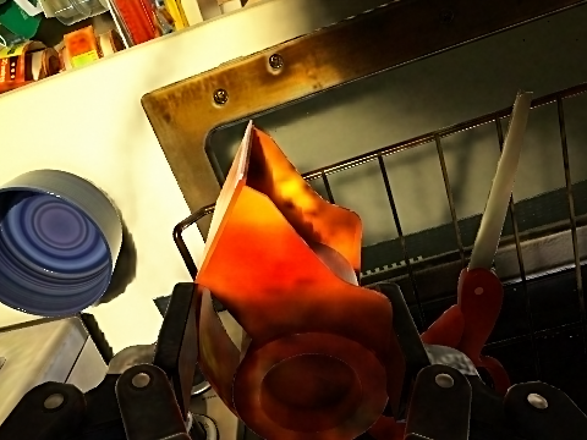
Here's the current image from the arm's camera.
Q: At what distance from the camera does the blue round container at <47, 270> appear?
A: 39 centimetres
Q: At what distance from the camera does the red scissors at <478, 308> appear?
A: 25 centimetres
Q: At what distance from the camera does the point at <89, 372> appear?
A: 39 centimetres
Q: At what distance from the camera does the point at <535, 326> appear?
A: 36 centimetres
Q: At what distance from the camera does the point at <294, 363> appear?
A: 15 centimetres
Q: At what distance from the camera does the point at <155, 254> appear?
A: 40 centimetres
